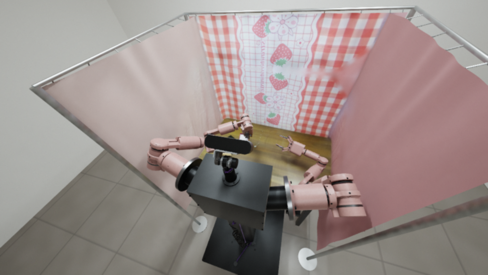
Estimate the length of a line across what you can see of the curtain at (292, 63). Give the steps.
Real size ≈ 84.0 cm
Endpoints: (292, 13), (292, 130)
Apparent size = 130 - 13 = 117 px
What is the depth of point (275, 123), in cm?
143.8
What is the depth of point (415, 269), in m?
1.29
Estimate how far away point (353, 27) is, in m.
0.78
